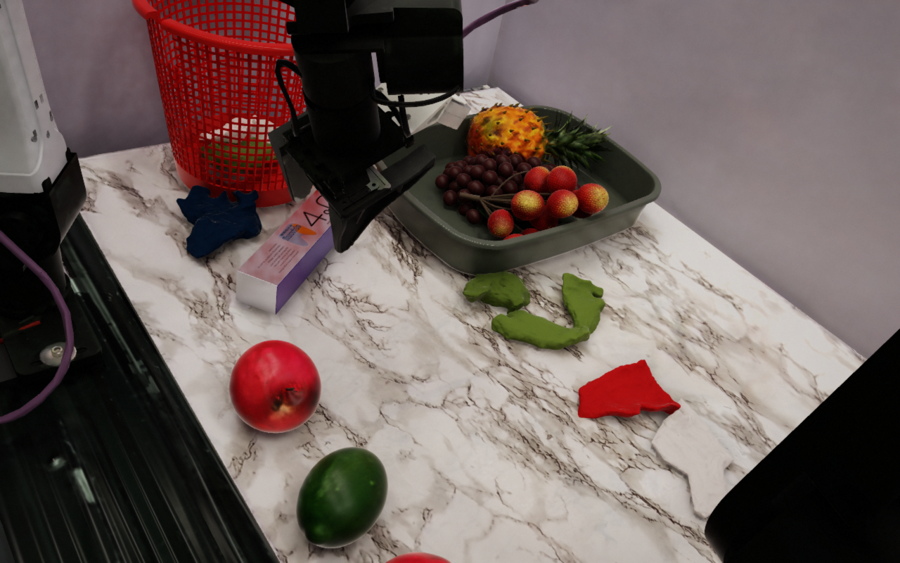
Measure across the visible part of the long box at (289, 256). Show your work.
True size ≈ 6.0 cm
Edges: (269, 237), (309, 275)
Apparent size = √((309 − 269)² + (275 − 237)²) = 55 px
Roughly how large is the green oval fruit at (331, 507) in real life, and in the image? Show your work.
True size ≈ 8.2 cm
Edges: (304, 535), (379, 459)
Apparent size = √((379 − 304)² + (535 − 459)²) = 107 px
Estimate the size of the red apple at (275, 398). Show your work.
True size ≈ 7.8 cm
Edges: (275, 340), (275, 432)
Apparent size = 432 − 340 = 92 px
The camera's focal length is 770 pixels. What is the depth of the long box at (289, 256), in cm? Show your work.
Depth = focal length × true size / apparent size = 770 × 6.0 / 55 = 84.0 cm
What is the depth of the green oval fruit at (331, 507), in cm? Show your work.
Depth = focal length × true size / apparent size = 770 × 8.2 / 107 = 59.0 cm
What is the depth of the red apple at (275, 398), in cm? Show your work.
Depth = focal length × true size / apparent size = 770 × 7.8 / 92 = 65.3 cm
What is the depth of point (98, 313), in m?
0.754
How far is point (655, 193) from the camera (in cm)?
99.3
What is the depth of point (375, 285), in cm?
85.8
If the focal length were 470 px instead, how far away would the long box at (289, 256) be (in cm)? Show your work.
Depth = focal length × true size / apparent size = 470 × 6.0 / 55 = 51.3 cm
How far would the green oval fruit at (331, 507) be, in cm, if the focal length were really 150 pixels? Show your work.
Depth = focal length × true size / apparent size = 150 × 8.2 / 107 = 11.5 cm
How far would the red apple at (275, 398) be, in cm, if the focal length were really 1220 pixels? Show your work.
Depth = focal length × true size / apparent size = 1220 × 7.8 / 92 = 103.4 cm
